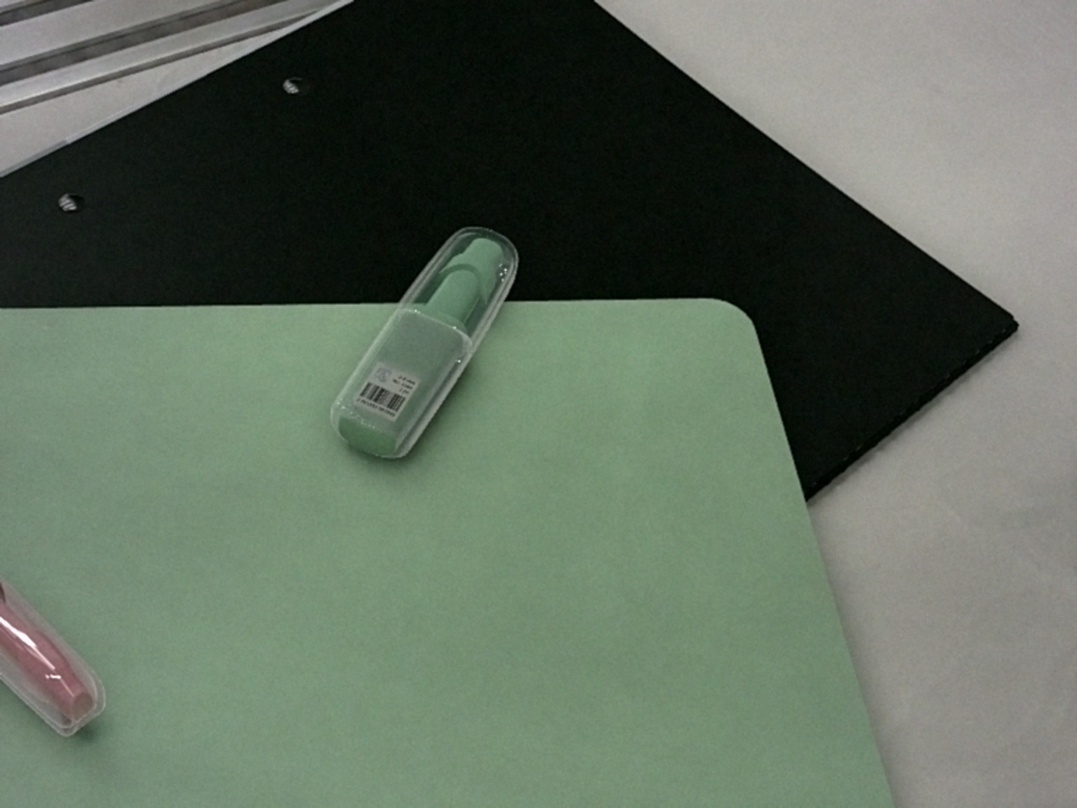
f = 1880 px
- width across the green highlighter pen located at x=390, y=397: 0.025 metres
